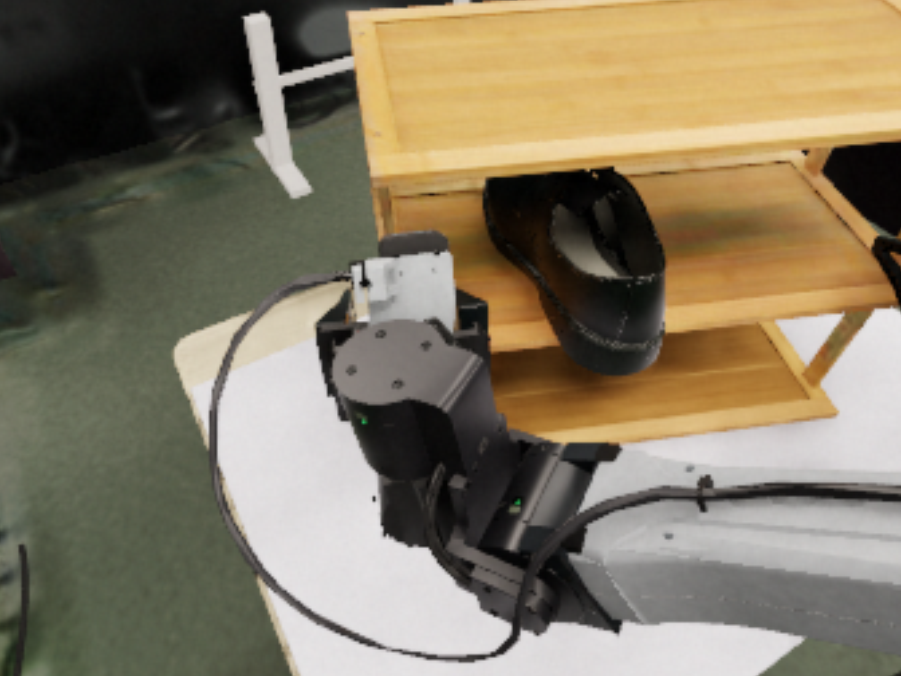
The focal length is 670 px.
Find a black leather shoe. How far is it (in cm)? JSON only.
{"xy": [610, 248], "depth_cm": 58.3}
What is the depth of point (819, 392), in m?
0.730
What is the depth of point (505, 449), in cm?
35.5
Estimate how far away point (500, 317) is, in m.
0.573
